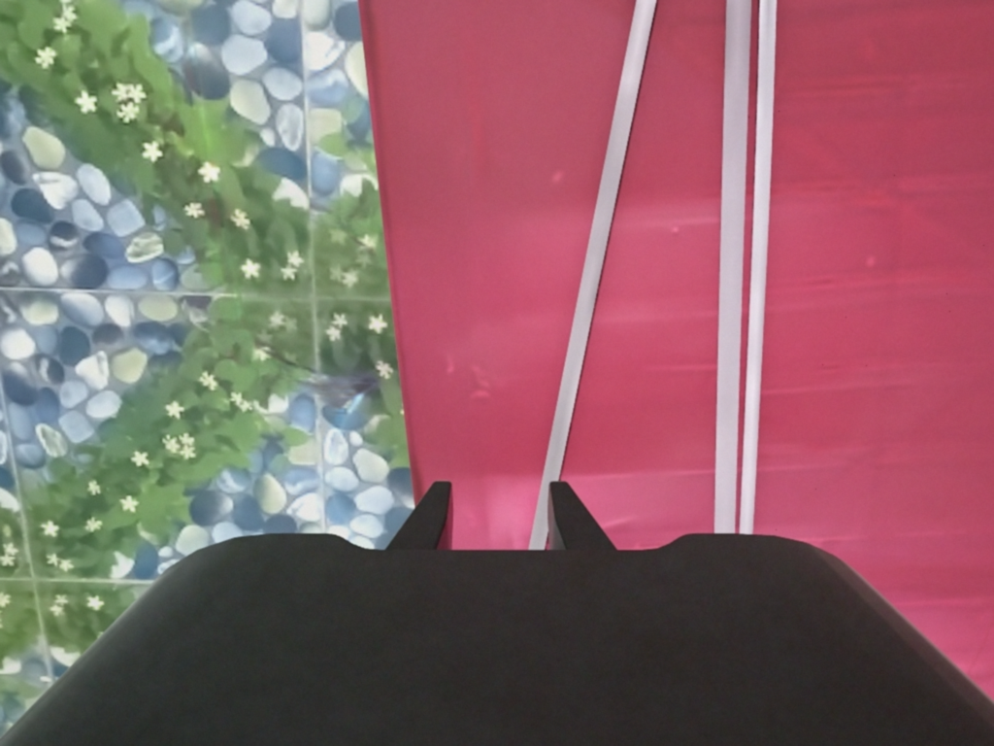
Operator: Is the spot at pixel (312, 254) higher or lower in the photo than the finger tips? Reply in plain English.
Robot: The spot at pixel (312, 254) is higher in the photo.
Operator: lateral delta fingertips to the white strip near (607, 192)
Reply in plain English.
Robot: The side-to-side move that centers the gripper on the white strip near (607, 192) is 4.7 centimetres to the right.
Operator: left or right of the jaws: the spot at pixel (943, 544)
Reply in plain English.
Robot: With respect to the fingers, the spot at pixel (943, 544) is located on the right.
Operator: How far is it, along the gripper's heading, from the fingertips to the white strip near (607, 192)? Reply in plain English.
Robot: The approach depth from the fingertips to the white strip near (607, 192) is about 16.7 centimetres.
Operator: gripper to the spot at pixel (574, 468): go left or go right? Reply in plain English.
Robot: Compared with the jaws, the spot at pixel (574, 468) is off to the right.
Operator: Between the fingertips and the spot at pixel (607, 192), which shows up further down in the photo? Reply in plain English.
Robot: In the photo, the fingertips appear further down.
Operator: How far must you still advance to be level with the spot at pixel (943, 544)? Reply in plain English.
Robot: Along the gripper's pointing direction, the spot at pixel (943, 544) lies ahead of the fingertips by 11.7 centimetres.
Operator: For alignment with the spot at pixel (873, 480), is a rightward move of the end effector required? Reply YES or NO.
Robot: YES
